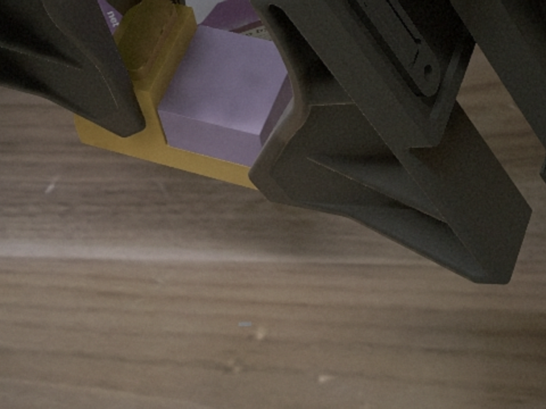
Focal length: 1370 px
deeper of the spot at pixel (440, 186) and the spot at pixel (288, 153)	spot at pixel (288, 153)
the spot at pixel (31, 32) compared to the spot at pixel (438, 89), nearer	spot at pixel (438, 89)
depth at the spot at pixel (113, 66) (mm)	367
